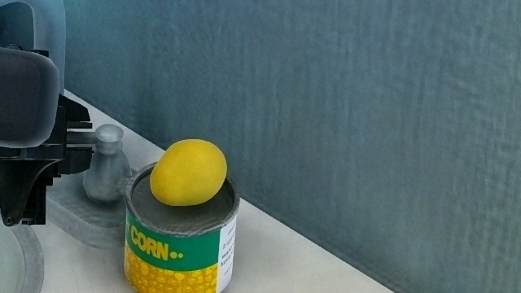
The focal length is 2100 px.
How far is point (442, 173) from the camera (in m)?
1.154
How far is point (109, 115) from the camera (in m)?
1.336
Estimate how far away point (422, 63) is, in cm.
112.5
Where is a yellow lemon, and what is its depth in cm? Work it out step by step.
Position in the image: (198, 181)
Edge pixels: (151, 172), (226, 172)
Apparent size = 226 - 151 = 75 px
Real size ~ 4.2 cm
Distance from the camera = focal length * real size / apparent size = 2100 * 4.2 / 75 = 117.6 cm
